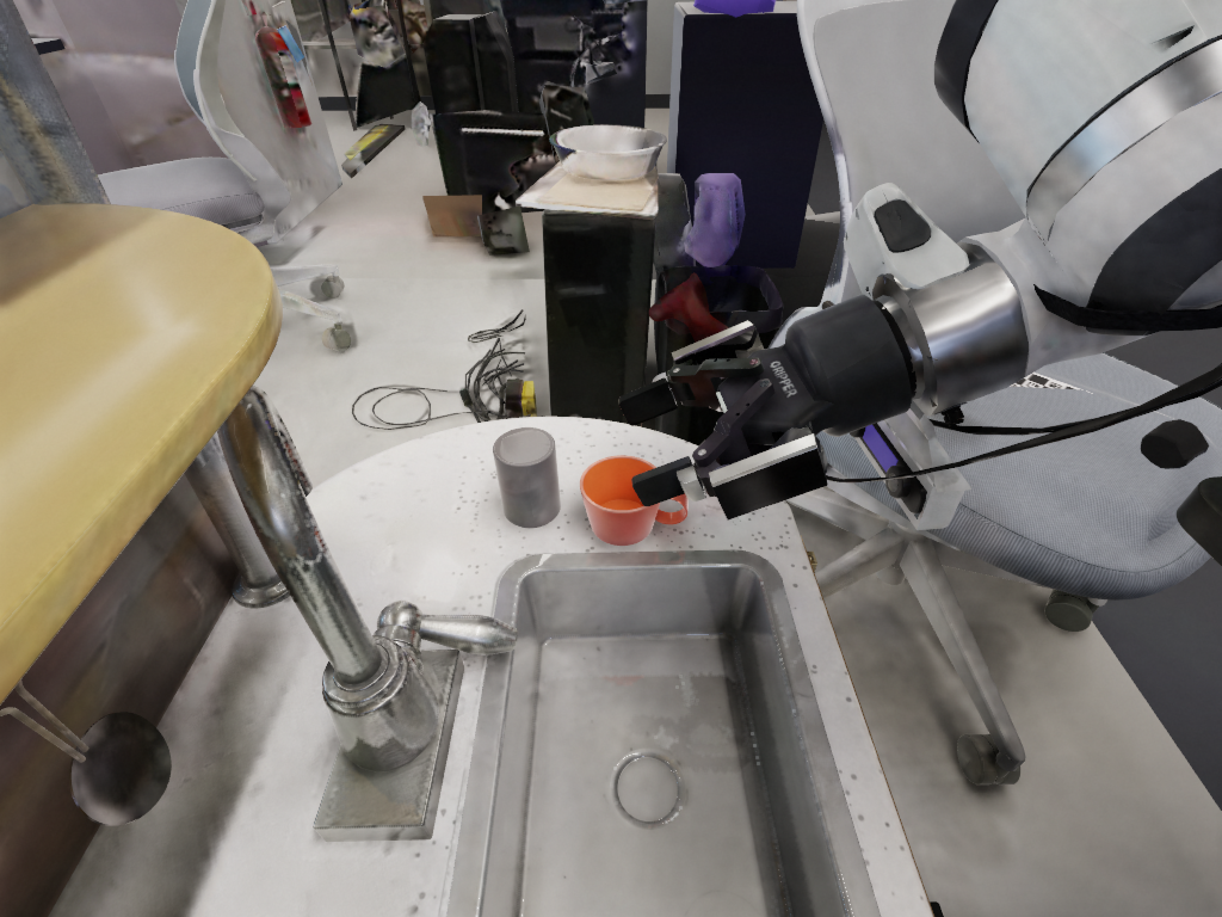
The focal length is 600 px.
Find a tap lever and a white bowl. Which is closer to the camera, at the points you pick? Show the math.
Tap lever: at (467, 633), depth ≈ 32.5 cm
White bowl: at (640, 146), depth ≈ 120.6 cm
Compare the depths: 32.5 < 120.6
Closer: tap lever
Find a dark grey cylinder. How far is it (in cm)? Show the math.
Location: (537, 503)
Opposite edges: (522, 427), (531, 527)
Apparent size = sqrt((531 - 522)^2 + (527 - 427)^2) = 100 px
Physical size ≈ 7.2 cm
Distance = focal length * physical size / apparent size = 600 * 7.2 / 100 = 43.2 cm
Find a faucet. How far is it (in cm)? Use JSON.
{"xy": [261, 465], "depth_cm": 20.4}
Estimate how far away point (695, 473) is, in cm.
33.2
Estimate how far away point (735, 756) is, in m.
0.375
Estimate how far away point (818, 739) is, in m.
0.313
